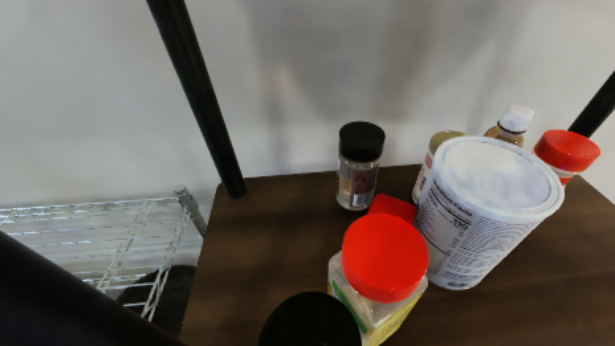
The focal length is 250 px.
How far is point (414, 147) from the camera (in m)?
0.551
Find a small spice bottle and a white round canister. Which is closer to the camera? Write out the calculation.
Small spice bottle: at (354, 192), depth ≈ 33.6 cm
White round canister: at (469, 247), depth ≈ 22.7 cm
Comparison: 22.7 < 33.6
Answer: white round canister
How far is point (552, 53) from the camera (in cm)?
44.1
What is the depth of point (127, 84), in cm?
39.4
